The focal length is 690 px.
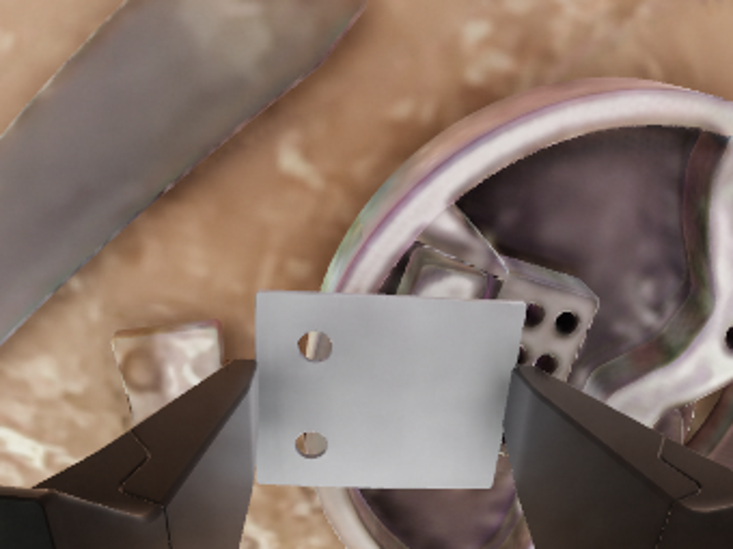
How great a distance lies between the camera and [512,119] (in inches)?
4.95

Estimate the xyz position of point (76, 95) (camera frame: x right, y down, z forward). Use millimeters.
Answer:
(-61, -39, 134)

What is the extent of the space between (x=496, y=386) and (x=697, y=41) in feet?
0.317

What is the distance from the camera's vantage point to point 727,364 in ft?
0.481

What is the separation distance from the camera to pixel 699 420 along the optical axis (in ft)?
0.587

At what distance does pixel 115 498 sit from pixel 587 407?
0.064 m

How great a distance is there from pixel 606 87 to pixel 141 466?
109 millimetres

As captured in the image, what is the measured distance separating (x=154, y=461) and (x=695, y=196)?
0.122 meters

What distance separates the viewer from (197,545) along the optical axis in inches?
2.84

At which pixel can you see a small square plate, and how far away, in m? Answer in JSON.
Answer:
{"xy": [440, 412], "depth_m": 0.114}

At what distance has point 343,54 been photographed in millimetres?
140

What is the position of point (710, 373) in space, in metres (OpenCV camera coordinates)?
(0.081, 0.022, 0.147)

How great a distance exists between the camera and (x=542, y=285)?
137 mm

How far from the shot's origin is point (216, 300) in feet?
0.517

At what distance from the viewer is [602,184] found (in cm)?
14.1
